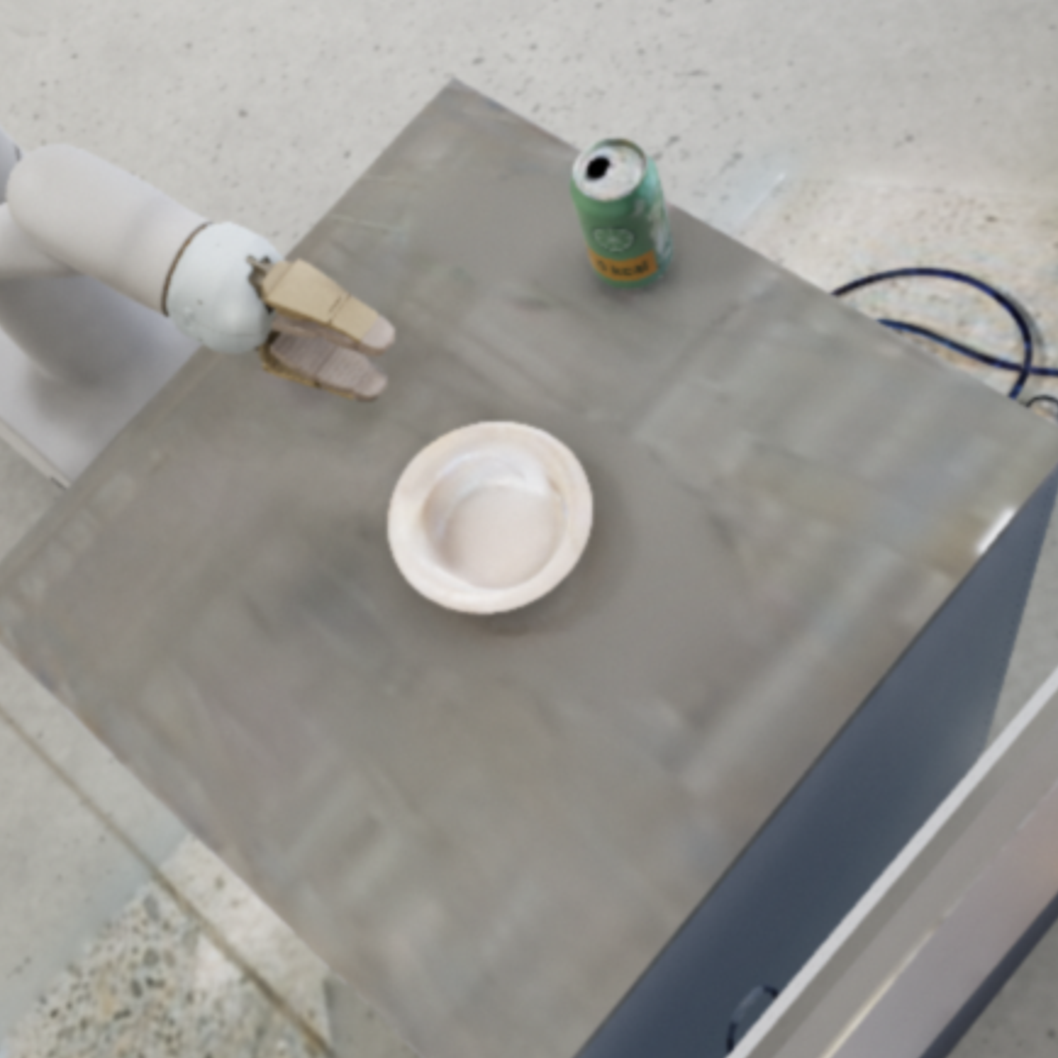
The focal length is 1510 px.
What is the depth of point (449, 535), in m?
1.14
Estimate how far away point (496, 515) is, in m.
1.14
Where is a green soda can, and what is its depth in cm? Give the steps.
Position in the image: (603, 176)
Edges: (580, 223), (664, 202)
Apparent span = √((664 − 580)² + (223 − 202)²) = 87 px
Actual span ≈ 6.4 cm
Distance from the camera = focal length × actual span ÷ apparent span = 1510 × 6.4 ÷ 87 = 111.1 cm
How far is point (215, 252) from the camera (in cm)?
110.9
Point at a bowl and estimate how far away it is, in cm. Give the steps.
Position in the image: (457, 520)
Edges: (388, 518), (592, 518)
Apparent span = 592 − 388 = 204 px
Actual span ≈ 15.2 cm
Distance from the camera = focal length × actual span ÷ apparent span = 1510 × 15.2 ÷ 204 = 112.5 cm
